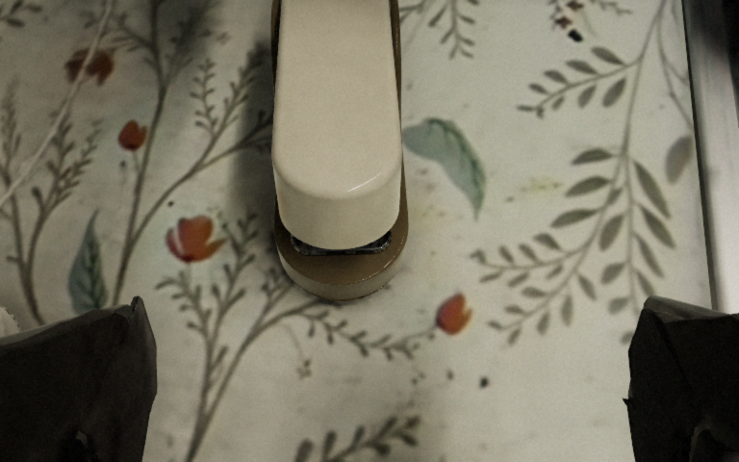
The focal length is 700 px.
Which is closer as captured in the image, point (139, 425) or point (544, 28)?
point (139, 425)

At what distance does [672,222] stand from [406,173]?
0.194ft

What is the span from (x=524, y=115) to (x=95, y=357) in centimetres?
12.9

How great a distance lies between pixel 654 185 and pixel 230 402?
0.338 ft

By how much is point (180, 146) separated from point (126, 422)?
10.2 cm

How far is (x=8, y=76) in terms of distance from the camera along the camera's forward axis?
171 millimetres

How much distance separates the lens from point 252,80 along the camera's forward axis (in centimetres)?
17.0

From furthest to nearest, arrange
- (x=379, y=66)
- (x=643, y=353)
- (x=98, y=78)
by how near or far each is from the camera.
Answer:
(x=98, y=78) → (x=379, y=66) → (x=643, y=353)

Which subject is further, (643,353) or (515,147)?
(515,147)

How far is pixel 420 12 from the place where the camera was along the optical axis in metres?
0.181

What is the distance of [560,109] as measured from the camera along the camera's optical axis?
0.545ft

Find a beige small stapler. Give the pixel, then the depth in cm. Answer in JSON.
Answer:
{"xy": [323, 184], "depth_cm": 10.8}

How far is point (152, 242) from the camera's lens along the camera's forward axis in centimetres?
14.9

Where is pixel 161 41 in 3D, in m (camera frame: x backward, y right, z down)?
(-0.176, -0.053, -0.048)

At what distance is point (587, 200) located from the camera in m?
0.154

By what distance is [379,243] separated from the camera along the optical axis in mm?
136

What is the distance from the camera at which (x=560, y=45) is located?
17.5cm

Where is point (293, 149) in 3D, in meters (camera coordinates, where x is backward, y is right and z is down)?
(-0.112, -0.012, -0.013)
